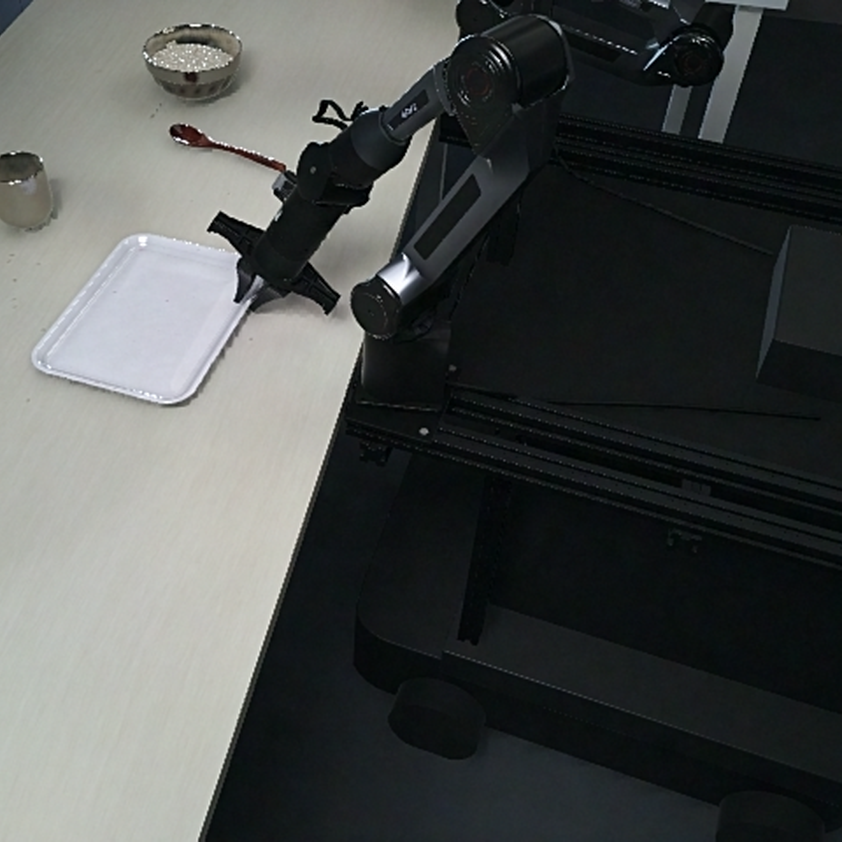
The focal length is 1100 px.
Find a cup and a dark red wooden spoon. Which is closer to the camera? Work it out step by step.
Cup: pixel (28, 185), depth ≈ 133.2 cm
Dark red wooden spoon: pixel (179, 130), depth ≈ 153.1 cm
Comparison: 133.2 < 153.1
Answer: cup
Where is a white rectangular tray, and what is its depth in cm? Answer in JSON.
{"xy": [164, 332], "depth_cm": 124.8}
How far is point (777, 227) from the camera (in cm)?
147.5
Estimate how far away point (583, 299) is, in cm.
137.0
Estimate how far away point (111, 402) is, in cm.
117.8
